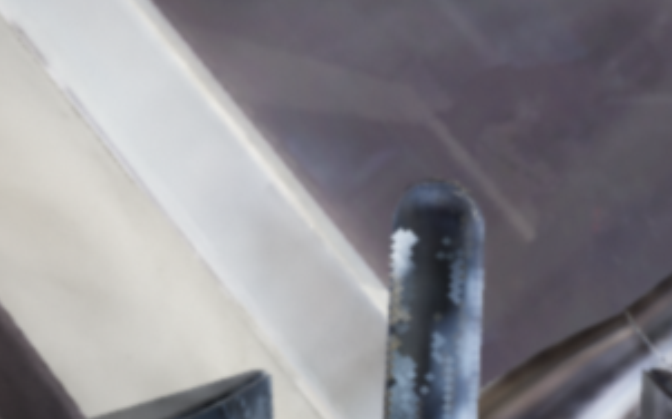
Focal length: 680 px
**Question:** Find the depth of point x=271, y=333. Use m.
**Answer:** 0.311m

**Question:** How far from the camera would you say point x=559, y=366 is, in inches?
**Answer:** 7.5in

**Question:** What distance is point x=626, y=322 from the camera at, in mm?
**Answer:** 187mm

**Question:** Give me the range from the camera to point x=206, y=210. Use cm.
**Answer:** 32.1cm

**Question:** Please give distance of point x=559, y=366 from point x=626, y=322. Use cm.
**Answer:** 2.4cm

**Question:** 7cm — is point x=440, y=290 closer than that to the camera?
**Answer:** no

